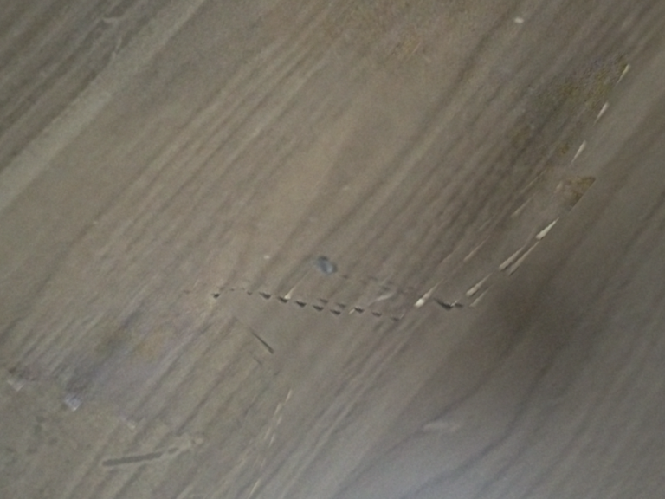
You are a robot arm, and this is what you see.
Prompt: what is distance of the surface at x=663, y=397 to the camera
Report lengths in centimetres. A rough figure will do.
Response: 28 cm

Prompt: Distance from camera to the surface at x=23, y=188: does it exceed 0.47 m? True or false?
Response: False

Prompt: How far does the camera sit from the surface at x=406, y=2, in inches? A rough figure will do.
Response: 13 in

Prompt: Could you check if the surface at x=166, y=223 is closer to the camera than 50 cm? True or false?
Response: True

